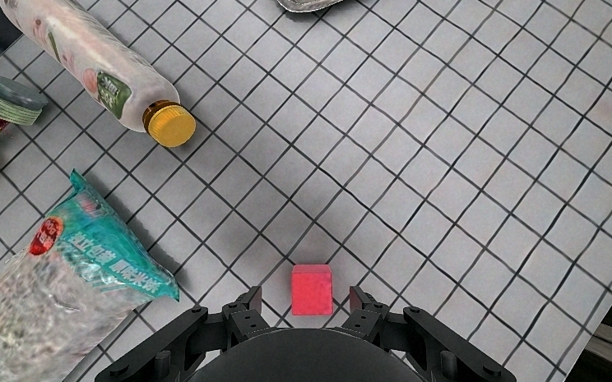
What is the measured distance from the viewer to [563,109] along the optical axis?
24.8 cm

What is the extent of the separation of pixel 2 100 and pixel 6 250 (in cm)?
15.6

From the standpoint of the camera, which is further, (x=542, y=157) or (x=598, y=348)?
(x=598, y=348)

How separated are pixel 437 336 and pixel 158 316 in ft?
0.834

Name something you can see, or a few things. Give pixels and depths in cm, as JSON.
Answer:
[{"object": "small pink cube", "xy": [315, 284], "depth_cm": 19.2}, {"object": "white bottle", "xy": [85, 35], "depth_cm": 20.0}]

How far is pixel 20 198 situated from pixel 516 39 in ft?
1.952

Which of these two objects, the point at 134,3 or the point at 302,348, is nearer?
the point at 302,348

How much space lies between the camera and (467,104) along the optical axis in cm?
25.0

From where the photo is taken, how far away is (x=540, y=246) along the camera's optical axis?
0.753ft

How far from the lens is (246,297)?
5.65 inches

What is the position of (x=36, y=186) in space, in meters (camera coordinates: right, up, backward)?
(-0.301, 0.006, -0.244)

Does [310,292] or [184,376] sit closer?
[184,376]

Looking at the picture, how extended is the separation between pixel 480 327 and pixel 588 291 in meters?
0.116

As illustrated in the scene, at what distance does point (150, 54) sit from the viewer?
0.262m

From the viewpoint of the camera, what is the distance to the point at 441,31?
261 mm

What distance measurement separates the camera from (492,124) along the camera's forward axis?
0.246 meters

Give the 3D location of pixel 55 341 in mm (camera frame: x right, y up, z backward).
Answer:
(-216, -130, -190)

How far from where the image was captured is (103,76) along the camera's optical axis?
0.628 ft
